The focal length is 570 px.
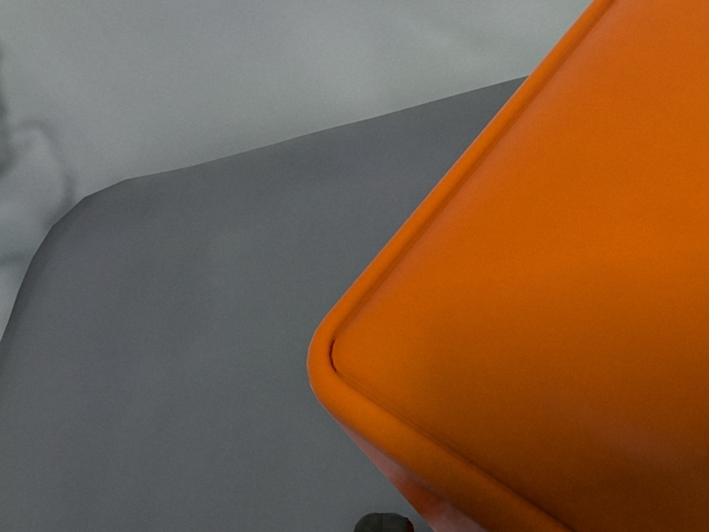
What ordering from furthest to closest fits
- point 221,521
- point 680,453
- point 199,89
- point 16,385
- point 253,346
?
point 199,89
point 16,385
point 253,346
point 221,521
point 680,453

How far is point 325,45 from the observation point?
184 millimetres

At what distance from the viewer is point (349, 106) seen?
0.669 feet

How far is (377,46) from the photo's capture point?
0.604 feet

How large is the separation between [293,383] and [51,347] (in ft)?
0.293

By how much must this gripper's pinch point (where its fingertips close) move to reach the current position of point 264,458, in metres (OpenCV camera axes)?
(-0.026, 0.001, 0.042)

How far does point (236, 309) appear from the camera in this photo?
0.167 m

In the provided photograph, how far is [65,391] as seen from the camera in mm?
169

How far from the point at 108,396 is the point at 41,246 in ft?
0.285

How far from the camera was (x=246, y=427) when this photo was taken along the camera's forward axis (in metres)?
0.142

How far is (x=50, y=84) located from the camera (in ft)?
0.658

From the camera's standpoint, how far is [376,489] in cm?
12.3

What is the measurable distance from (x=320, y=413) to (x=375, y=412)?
0.091 metres

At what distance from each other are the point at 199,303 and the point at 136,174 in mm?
88

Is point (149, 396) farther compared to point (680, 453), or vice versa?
point (149, 396)

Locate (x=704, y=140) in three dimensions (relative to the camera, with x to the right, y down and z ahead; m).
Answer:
(0.032, -0.011, 0.052)

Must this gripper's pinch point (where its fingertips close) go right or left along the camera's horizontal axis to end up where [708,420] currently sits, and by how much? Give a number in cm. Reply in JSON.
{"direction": "right", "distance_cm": 1.9}

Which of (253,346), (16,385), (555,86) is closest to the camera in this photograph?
(555,86)

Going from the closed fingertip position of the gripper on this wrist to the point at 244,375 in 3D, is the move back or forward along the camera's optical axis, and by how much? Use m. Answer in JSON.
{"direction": "forward", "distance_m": 0.058}

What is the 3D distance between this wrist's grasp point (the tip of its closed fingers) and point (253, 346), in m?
0.074

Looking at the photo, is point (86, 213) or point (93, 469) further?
point (86, 213)

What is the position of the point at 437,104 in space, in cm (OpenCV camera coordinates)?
(2.8, -5.4, 19.3)

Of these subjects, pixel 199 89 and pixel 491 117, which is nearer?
pixel 491 117

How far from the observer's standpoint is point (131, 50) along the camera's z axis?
19.8 centimetres

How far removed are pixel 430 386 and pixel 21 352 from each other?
7.05 inches

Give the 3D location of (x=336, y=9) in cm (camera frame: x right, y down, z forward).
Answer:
(-0.6, -7.8, 17.4)

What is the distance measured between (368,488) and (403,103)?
0.133m
